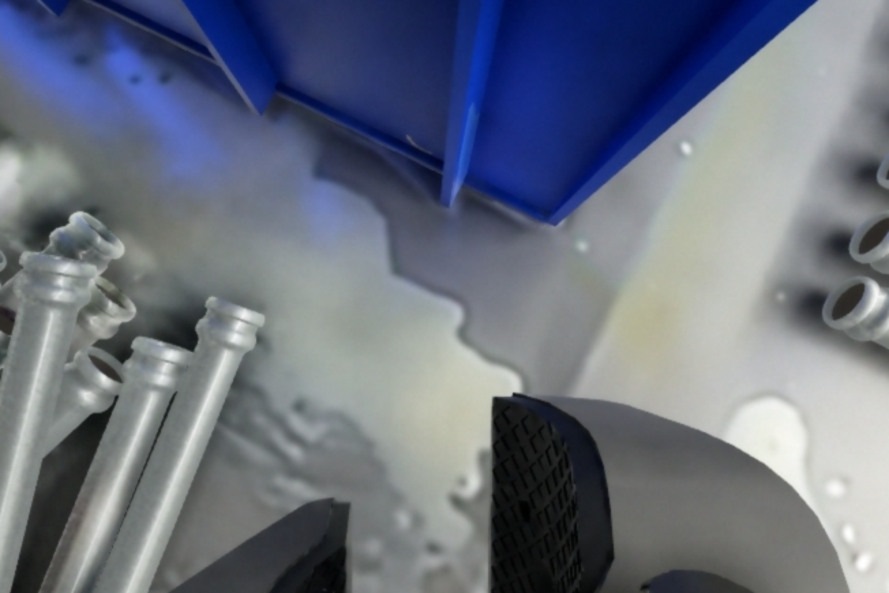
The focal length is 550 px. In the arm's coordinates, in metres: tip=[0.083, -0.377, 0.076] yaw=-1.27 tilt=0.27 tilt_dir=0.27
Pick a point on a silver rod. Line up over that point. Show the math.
Silver rod: at (6, 451)
Where the gripper would land: (422, 477)
Gap right in the picture ≈ -0.089 m
Gap up in the picture ≈ 0.010 m
Picture right, in the arm's axes = (cos(yaw), sin(yaw)) = (cos(-1.27), sin(-1.27)) = (0.296, -0.955)
Picture up, in the arm's axes = (-sin(yaw), cos(yaw)) = (0.955, 0.296)
Move = gap right × picture right + gap up × picture up = -0.089 × (0.296, -0.955) + 0.010 × (0.955, 0.296) = (-0.017, 0.088) m
Goal = tip + move = (0.083, -0.377) + (-0.017, 0.088) = (0.066, -0.289) m
Length of the move = √((-0.017)² + 0.088²) = 0.090 m
Lined up before moving (within 0.02 m)? 0.090 ≥ 0.02, so no
